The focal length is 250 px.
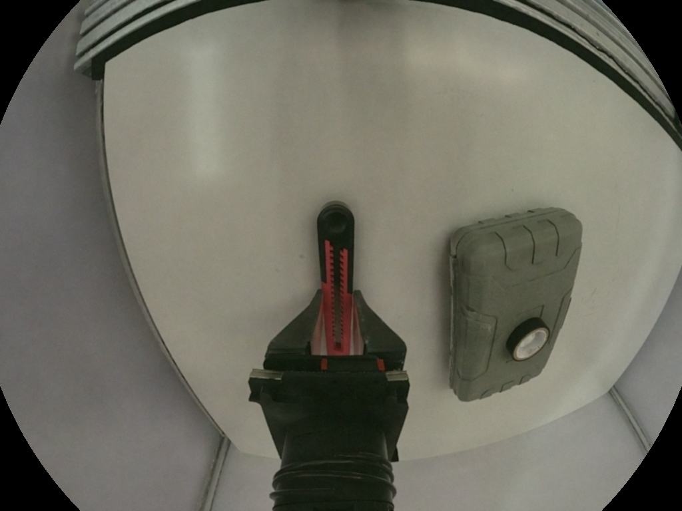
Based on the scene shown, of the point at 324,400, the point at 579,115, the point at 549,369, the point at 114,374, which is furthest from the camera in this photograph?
the point at 549,369

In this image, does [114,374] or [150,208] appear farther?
[114,374]

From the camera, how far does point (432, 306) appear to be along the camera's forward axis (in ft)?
0.715

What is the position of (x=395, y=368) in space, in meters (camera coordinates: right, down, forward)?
(0.030, 0.062, 0.127)

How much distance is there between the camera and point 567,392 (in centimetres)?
32.9

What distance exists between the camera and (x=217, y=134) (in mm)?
157

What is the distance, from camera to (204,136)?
6.16 inches

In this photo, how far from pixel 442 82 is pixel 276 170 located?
136 mm

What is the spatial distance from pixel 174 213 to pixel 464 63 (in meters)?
0.260

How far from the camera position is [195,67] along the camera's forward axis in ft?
0.431

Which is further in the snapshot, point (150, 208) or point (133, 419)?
point (133, 419)

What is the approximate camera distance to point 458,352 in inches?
7.95

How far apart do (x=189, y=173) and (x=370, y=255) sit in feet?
0.528

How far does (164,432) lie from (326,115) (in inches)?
19.40

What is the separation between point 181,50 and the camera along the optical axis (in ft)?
0.403

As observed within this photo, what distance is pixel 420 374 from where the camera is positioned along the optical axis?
262mm

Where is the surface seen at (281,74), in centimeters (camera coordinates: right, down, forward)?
(-4.1, -12.4, 13.9)
